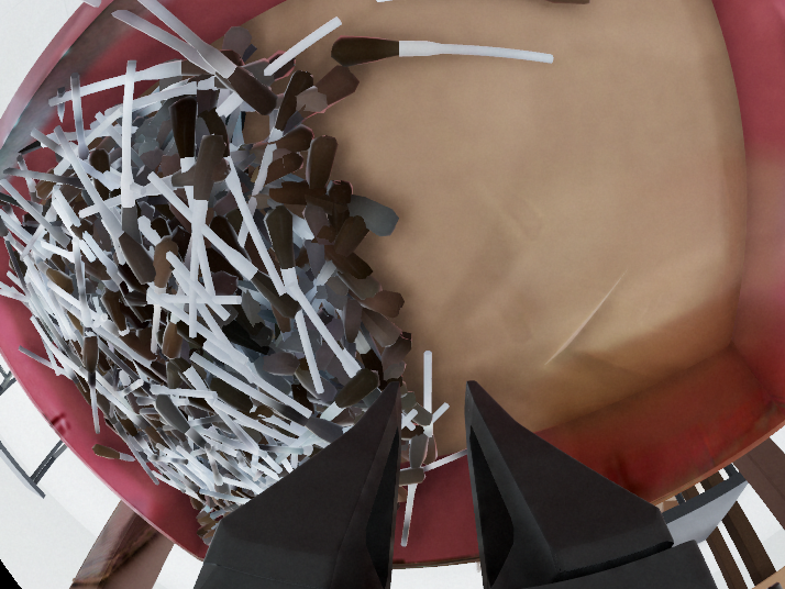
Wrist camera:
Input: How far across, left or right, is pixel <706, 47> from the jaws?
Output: 9.0 cm to the right, more or less.
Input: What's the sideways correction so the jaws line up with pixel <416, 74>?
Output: For pixel <416, 74>: 0.5 cm to the left.
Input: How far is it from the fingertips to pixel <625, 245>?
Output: 8.0 cm from the fingertips.
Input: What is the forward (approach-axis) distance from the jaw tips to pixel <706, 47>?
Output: 0.9 cm or so.
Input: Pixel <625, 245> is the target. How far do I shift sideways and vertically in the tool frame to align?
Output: It's 6.3 cm to the right and 4.9 cm up in the gripper's frame.
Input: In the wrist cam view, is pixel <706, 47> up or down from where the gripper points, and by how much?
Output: Nudge it 12.1 cm up.
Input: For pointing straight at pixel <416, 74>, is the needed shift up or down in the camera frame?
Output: That's a move up.
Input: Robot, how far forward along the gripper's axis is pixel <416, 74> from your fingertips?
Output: About 0.9 cm.
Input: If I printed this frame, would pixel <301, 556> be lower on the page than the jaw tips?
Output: Yes.
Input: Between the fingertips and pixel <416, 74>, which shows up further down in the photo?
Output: The fingertips are further down in the photo.
